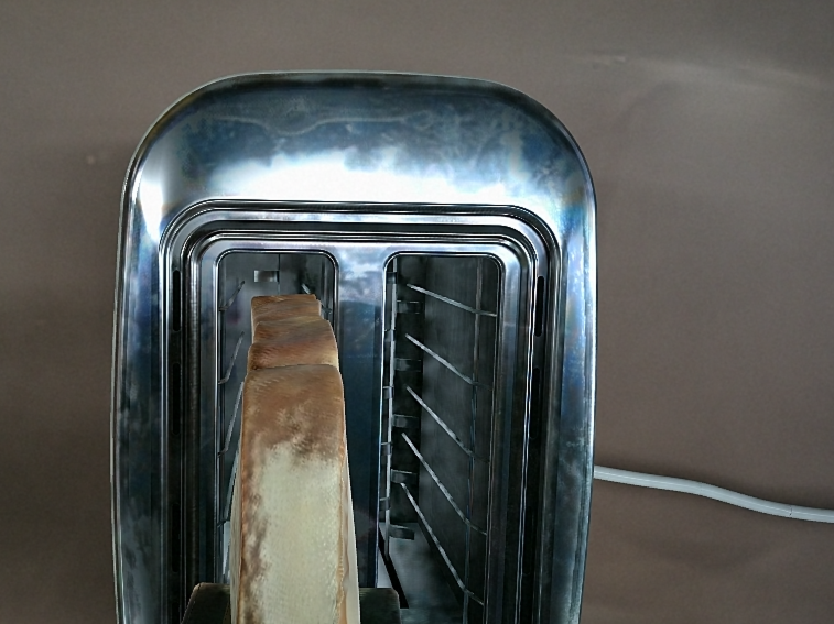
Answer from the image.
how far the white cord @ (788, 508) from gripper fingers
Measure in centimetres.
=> 40.9
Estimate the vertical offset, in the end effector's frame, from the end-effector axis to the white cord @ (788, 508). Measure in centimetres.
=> down 8.1
